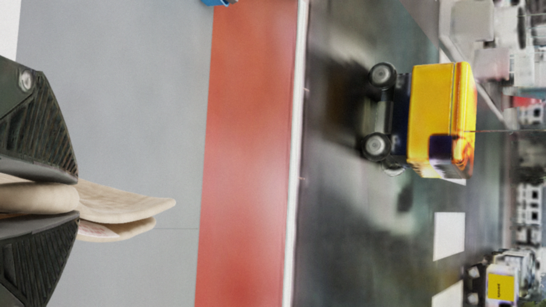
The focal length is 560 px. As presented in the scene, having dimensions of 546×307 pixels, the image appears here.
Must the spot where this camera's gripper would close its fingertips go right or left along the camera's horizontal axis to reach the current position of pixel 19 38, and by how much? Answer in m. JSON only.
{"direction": "left", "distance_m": 0.624}

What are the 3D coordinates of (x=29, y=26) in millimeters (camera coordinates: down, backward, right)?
(-356, -1587, -685)

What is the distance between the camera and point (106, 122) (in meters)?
1.853

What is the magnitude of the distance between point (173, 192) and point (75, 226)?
201.0 cm

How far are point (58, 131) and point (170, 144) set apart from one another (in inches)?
78.79

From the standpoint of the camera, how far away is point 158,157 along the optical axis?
2090mm

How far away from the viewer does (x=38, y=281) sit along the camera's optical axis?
15.9cm

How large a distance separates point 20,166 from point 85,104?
66.85 inches

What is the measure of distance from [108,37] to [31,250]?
1814mm

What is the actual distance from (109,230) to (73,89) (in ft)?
5.244

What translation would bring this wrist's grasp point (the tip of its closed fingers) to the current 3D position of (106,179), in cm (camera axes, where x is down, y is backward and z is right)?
(7.1, -165.4, -47.3)

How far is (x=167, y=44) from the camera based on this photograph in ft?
6.981

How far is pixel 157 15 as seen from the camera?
207.7 centimetres

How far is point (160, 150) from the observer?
2100 mm

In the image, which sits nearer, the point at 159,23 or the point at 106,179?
the point at 106,179

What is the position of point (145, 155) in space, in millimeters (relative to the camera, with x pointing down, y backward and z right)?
(9, -2027, -457)

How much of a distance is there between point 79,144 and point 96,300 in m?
0.511

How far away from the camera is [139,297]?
6.574 feet

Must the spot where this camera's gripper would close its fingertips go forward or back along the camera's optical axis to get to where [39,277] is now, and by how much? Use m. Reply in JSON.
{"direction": "back", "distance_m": 0.039}

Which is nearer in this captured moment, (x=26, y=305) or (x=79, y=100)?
(x=26, y=305)

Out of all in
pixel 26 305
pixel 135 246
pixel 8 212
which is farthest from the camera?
pixel 135 246

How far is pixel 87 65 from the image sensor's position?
1779mm

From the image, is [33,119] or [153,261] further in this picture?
[153,261]

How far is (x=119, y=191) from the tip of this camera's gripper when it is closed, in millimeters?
83

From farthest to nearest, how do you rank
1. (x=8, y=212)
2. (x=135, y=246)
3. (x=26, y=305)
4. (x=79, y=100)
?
(x=135, y=246) → (x=79, y=100) → (x=8, y=212) → (x=26, y=305)

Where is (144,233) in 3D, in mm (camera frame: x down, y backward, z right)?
(288, -2026, -460)

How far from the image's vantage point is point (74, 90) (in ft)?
5.682
